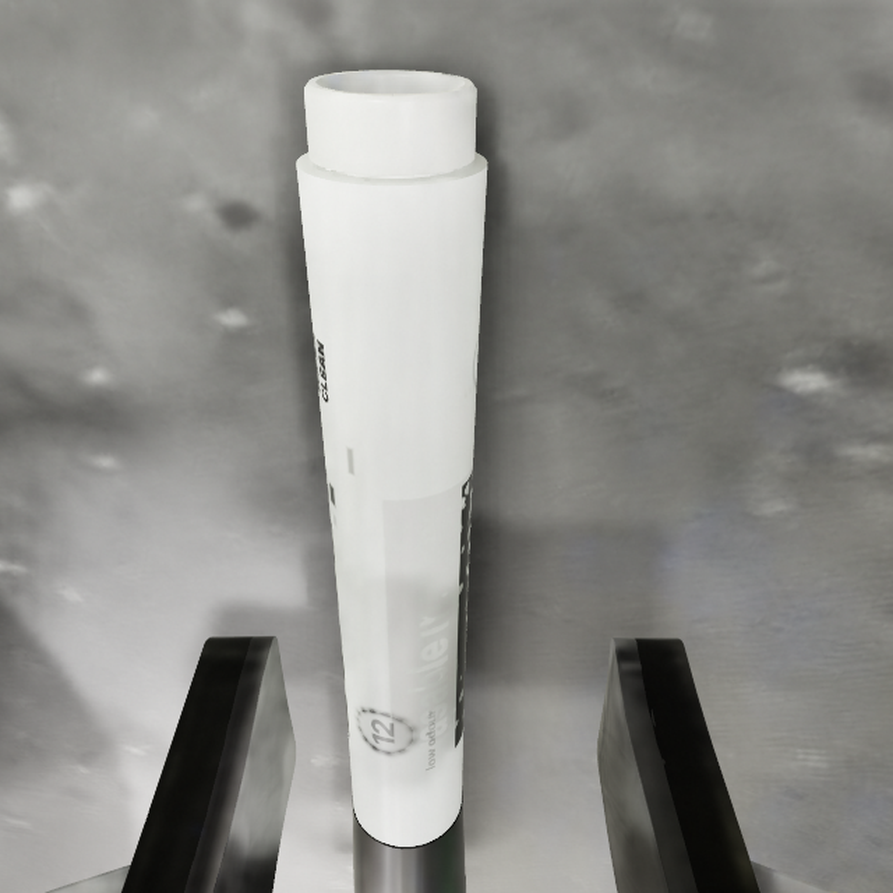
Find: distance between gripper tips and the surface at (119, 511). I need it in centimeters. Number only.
5.0
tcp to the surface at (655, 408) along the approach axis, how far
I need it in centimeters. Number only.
1.5
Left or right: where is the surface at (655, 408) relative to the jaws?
right
